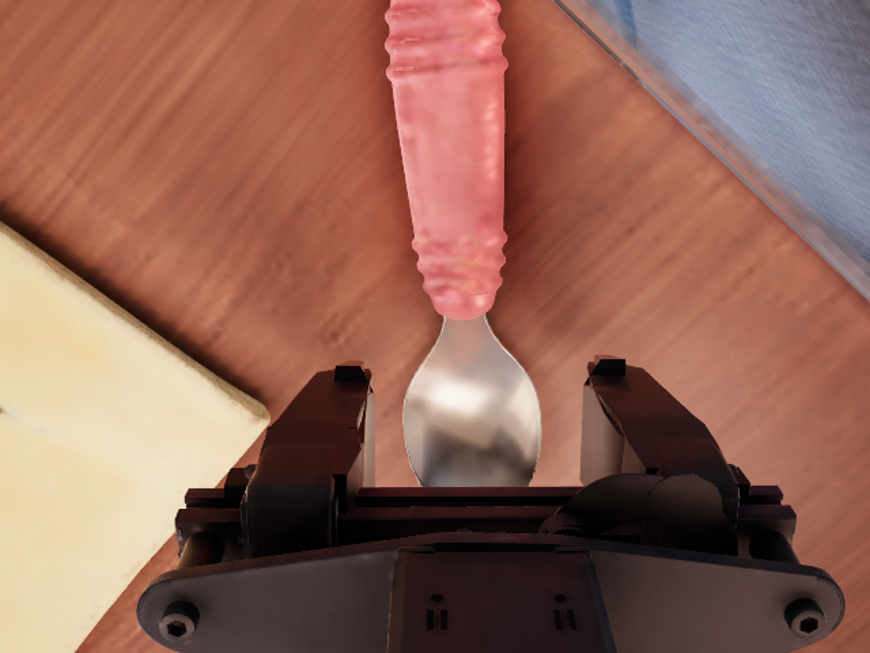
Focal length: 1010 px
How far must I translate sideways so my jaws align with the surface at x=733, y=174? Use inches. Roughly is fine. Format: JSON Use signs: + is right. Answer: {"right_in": 2}
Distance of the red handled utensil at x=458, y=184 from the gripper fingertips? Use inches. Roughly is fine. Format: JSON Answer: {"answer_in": 2}
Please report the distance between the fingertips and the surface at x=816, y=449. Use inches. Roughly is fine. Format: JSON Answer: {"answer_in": 3}
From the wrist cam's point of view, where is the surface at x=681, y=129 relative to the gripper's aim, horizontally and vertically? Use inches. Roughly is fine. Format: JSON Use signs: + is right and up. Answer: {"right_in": 2, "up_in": 2}
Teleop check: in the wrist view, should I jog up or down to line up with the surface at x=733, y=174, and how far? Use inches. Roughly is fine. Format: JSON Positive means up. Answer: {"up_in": 2}
